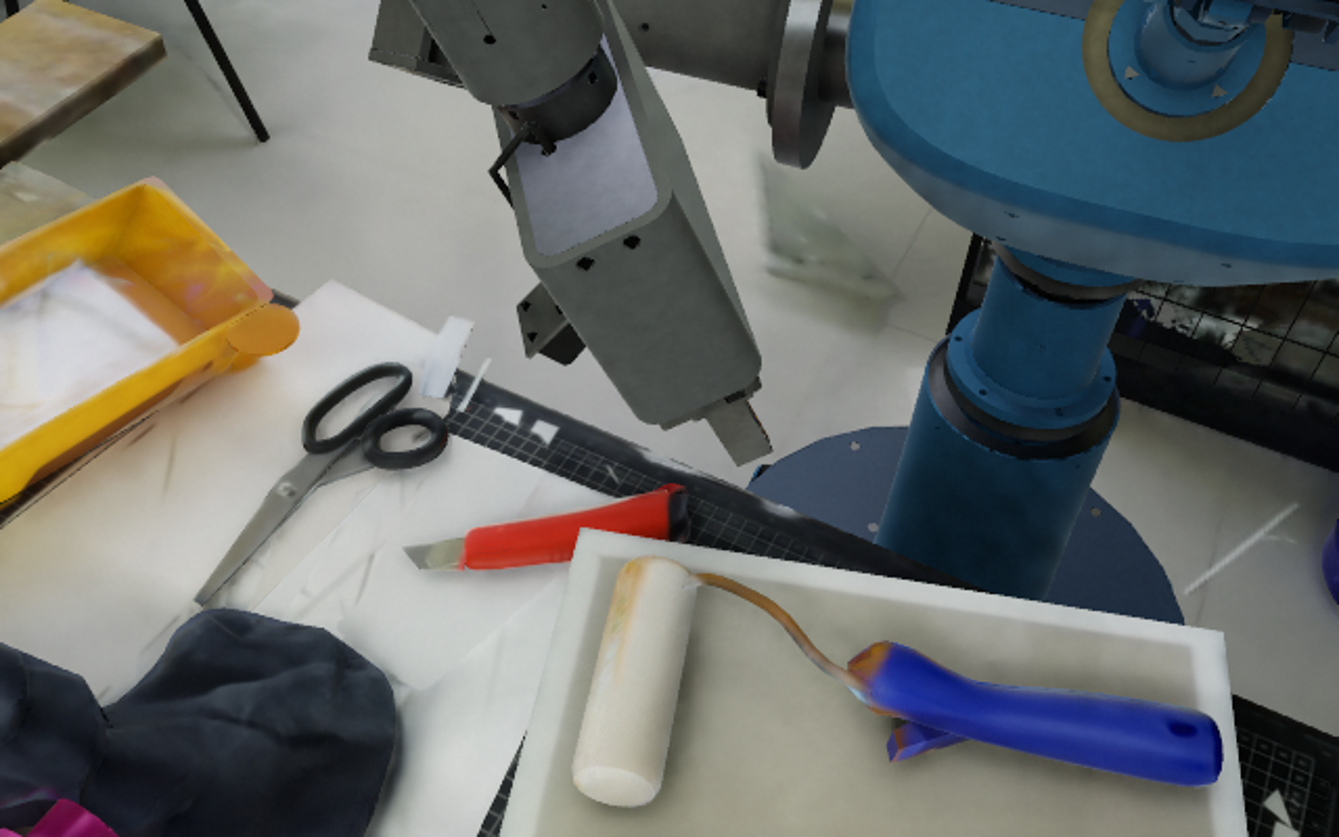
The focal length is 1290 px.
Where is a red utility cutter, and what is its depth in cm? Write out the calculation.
Pixel: (505, 538)
Edges: (410, 557), (690, 511)
Span in the image = √((690 - 410)² + (557 - 511)²) = 284 px
True span ≈ 16.4 cm
Distance from the camera = focal length · true span / span in the image = 1290 · 16.4 / 284 = 74.5 cm
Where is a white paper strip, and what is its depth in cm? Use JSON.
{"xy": [438, 354], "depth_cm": 85.5}
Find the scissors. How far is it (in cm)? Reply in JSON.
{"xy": [325, 459], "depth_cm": 78.8}
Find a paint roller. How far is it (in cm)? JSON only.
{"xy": [873, 676], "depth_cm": 54.8}
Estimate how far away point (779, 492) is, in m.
1.473
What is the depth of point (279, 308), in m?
0.806
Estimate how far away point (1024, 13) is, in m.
0.608
